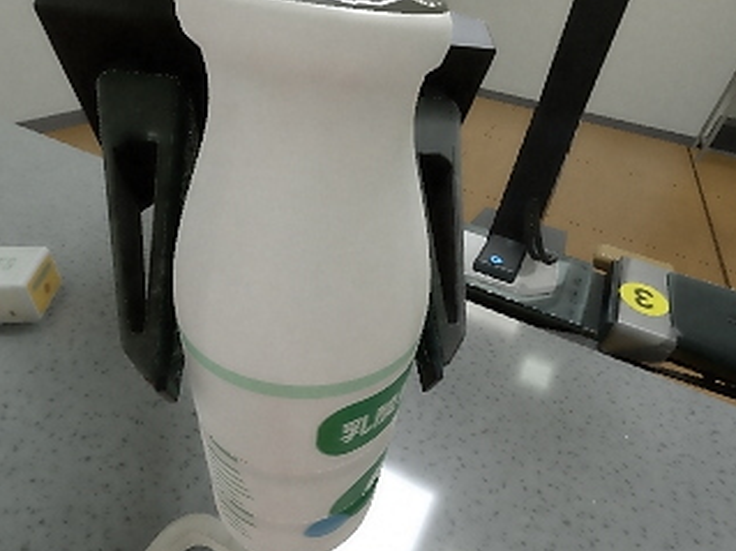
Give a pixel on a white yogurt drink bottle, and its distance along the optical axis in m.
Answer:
[305,307], 0.064 m

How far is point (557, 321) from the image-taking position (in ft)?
1.506

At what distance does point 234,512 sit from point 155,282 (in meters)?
0.064

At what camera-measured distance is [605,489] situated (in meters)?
0.260

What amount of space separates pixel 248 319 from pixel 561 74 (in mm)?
501

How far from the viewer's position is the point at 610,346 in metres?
0.438

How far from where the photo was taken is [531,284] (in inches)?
19.35

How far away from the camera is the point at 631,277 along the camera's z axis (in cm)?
49.6

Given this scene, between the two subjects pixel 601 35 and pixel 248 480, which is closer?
pixel 248 480

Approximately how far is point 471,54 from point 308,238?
0.083 meters

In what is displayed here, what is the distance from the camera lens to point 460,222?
0.347 feet

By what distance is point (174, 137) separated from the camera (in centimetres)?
9.9

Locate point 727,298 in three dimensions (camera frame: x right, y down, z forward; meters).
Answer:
(0.396, 0.028, 0.479)

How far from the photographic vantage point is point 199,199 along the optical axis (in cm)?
6.7

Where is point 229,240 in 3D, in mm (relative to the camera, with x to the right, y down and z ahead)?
(-20, -5, 63)

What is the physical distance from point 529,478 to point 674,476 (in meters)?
0.101

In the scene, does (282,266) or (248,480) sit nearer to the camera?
(282,266)

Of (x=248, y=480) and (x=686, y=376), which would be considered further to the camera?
(x=686, y=376)
